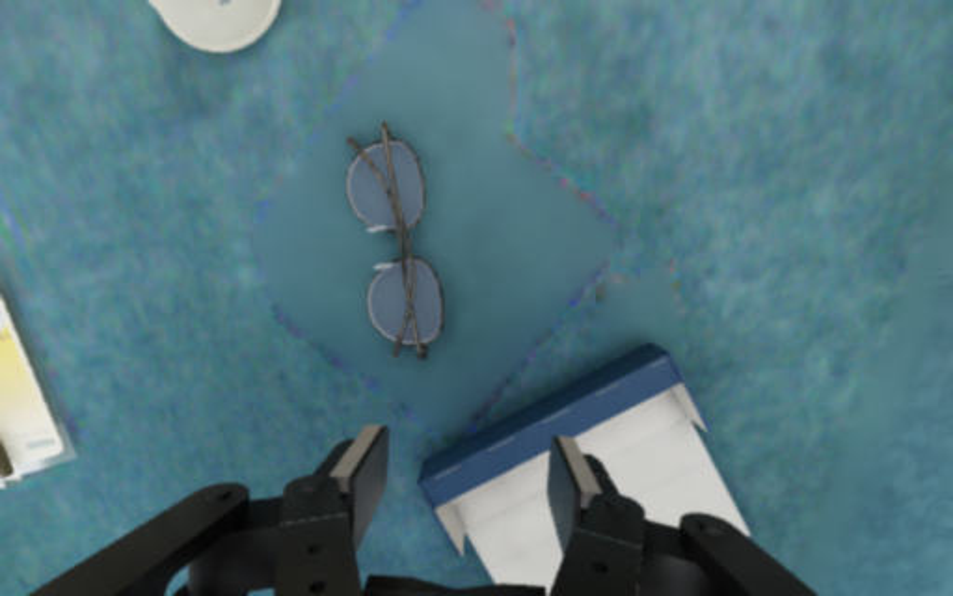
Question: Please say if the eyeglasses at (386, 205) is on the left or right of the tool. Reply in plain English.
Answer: Pretty sure it's left.

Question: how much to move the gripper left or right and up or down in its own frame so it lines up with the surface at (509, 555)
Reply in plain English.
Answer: It's 2.0 cm right and 11.8 cm down.

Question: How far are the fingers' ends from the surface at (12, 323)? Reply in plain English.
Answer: 30.4 cm, roughly.

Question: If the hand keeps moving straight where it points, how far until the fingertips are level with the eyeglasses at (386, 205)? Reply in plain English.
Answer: Something like 12.5 cm.

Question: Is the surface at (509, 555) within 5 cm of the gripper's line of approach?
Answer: no

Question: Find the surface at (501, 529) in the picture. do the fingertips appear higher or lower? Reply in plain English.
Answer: In the picture, the fingertips appear higher than the surface at (501, 529).

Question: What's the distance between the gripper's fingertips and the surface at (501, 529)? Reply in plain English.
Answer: It's 16.0 cm.

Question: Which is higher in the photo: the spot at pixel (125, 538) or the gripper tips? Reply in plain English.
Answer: In the photo, the gripper tips appear higher than the spot at pixel (125, 538).

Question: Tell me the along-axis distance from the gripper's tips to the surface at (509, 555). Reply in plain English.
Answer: The surface at (509, 555): 12.3 cm.

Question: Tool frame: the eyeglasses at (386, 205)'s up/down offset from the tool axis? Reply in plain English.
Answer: A correction of 9.5 cm up.

